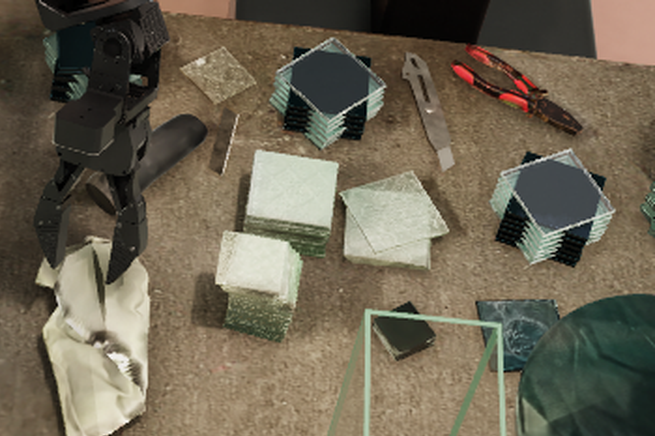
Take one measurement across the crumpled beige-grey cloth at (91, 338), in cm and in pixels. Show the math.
Actual size ≈ 10.7 cm
Edges: (45, 344), (147, 333)
Size in the image = √((147 − 45)² + (344 − 333)²) = 103 px
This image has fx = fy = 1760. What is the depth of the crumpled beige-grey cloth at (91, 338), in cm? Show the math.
Depth = focal length × actual size ÷ size in the image = 1760 × 10.7 ÷ 103 = 182.8 cm
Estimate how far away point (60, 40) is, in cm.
201.6
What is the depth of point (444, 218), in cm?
200.4
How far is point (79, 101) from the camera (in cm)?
164.3
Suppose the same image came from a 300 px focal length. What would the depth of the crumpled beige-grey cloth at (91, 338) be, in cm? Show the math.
Depth = focal length × actual size ÷ size in the image = 300 × 10.7 ÷ 103 = 31.2 cm
